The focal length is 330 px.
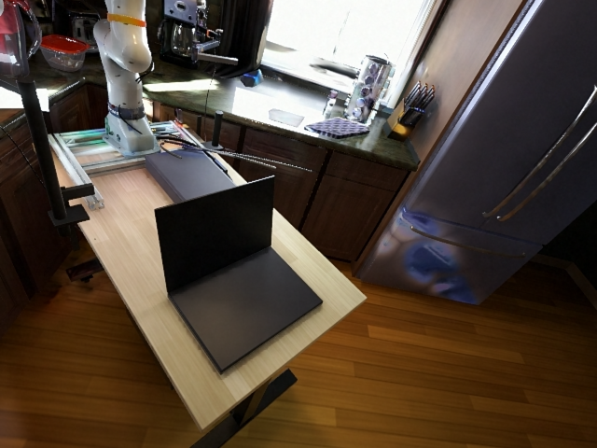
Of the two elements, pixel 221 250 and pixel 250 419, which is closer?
pixel 221 250

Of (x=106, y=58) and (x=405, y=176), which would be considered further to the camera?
(x=405, y=176)

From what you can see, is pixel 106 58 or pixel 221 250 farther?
pixel 106 58

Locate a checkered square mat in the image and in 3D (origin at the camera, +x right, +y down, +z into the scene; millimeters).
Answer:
(332, 124), at (179, -522, 1714)

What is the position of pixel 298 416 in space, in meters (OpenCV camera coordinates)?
(0.002, 0.893, 1.512)

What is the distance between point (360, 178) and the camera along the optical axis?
177.0cm

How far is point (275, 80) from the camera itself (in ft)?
6.641

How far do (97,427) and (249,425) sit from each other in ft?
1.967

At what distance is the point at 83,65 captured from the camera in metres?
1.467

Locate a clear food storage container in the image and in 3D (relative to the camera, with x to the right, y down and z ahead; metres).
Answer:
[52,58], at (-1.011, -0.681, 1.342)

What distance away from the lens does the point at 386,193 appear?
6.011ft

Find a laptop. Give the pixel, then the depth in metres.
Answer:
(256, 282), 0.963 metres

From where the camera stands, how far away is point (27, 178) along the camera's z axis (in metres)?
1.225

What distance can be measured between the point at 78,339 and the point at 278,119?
1.386 metres

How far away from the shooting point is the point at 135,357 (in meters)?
1.503

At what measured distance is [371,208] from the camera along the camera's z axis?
6.281ft

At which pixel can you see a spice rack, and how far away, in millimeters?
(367, 102), 1819 millimeters

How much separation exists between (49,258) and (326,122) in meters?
1.475

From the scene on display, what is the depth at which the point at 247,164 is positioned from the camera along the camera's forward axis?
5.666 feet

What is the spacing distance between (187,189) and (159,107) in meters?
0.677

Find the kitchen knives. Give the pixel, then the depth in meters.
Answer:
(409, 118), 1.719 meters

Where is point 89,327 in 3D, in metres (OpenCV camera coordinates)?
(-0.990, 0.487, 1.541)
